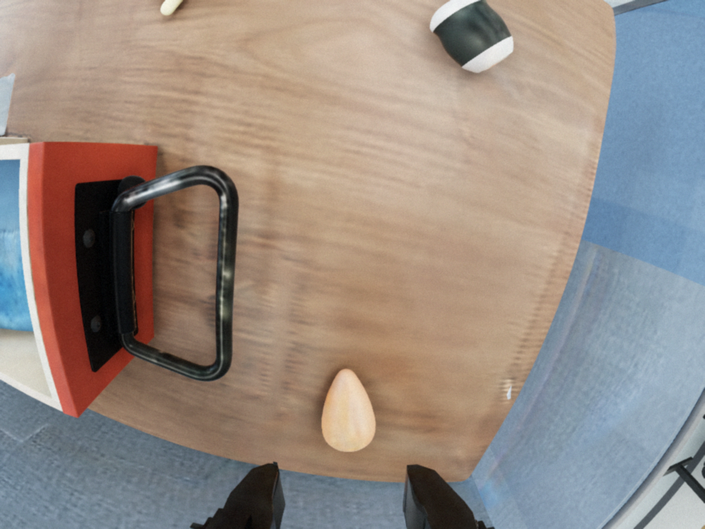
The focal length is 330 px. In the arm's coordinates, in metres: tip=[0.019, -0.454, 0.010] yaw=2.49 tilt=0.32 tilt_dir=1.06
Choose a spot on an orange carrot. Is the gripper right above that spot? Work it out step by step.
Orange carrot: pixel (349, 404)
Spot straight below the gripper: (342, 402)
Gap right in the image ≈ 0.003 m
Gap up in the image ≈ -0.001 m
Image right, in the arm's axes = (cos(yaw), sin(yaw)) = (cos(2.49), sin(2.49)) = (-0.795, 0.606)
Image up, in the arm's axes = (-sin(yaw), cos(yaw)) = (-0.606, -0.795)
Move = gap right · image right + gap up · image up = 0.003 · (-0.795, 0.606) + (-0.001) · (-0.606, -0.795) = (-0.002, 0.003) m
Goal = tip + move = (0.019, -0.454) + (-0.002, 0.003) = (0.017, -0.451) m
Length of the move = √((-0.002)² + 0.003²) = 0.004 m
Lined up (within 0.02 m)? 0.004 < 0.02, so yes
